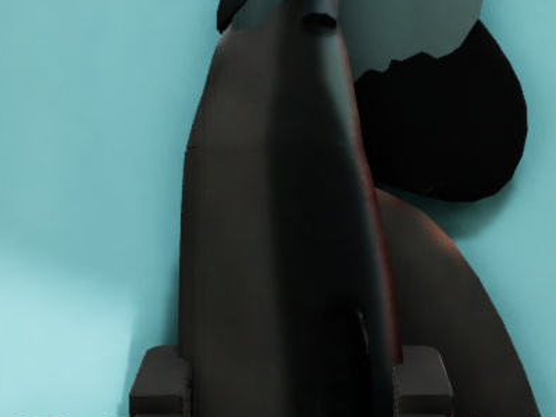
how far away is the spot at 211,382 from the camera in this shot Estimated at 13.7 centimetres.
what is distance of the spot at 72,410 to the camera Maybe 15.7 centimetres.
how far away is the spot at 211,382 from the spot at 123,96 They're about 6.1 centimetres apart.
